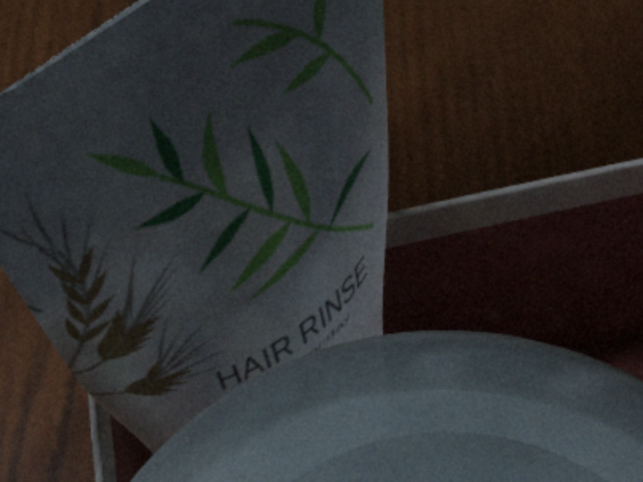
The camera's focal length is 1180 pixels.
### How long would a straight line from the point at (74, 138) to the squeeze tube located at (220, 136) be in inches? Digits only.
1

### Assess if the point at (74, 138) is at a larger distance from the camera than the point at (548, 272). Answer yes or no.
no

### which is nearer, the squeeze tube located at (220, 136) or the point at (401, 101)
squeeze tube located at (220, 136)

